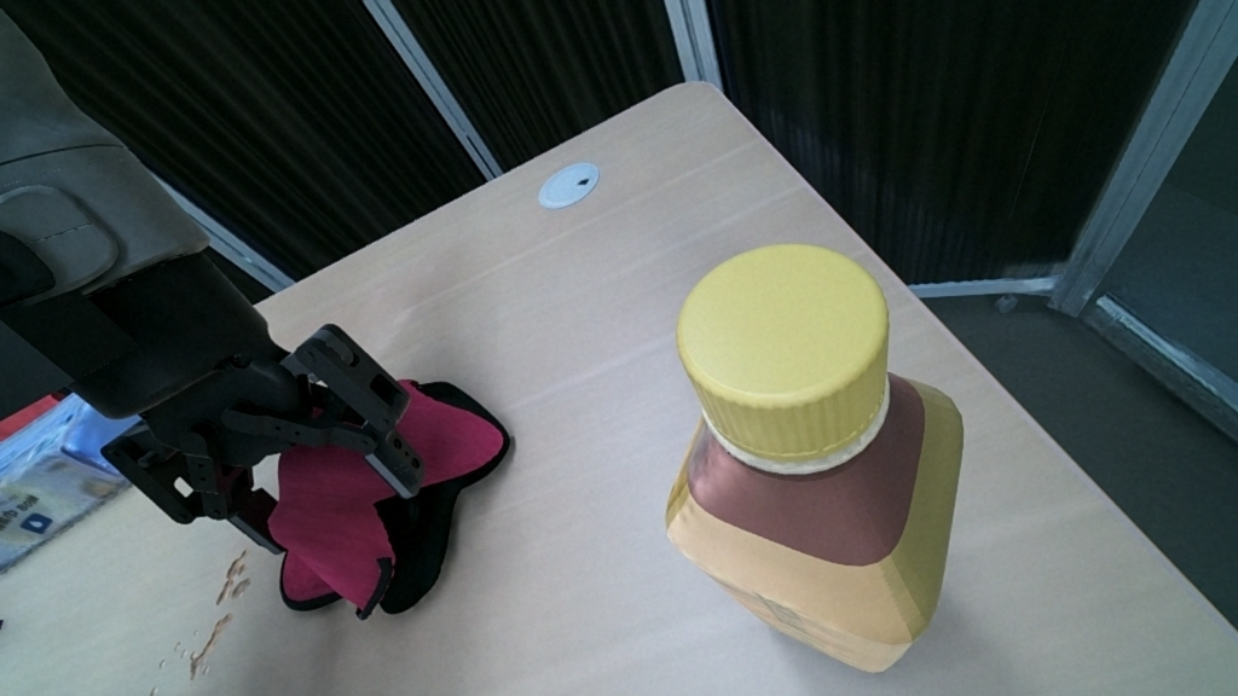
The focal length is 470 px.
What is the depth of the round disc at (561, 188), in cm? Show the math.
Actual span ≈ 7.0 cm
Edge pixels: (540, 199), (597, 171)
Apparent span = sqrt((597 - 540)^2 + (199 - 171)^2) = 64 px
Distance = focal length * actual span / apparent span = 470 * 7.0 / 64 = 51.4 cm
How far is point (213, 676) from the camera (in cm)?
33.5
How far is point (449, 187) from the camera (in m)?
0.990
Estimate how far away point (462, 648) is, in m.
0.279
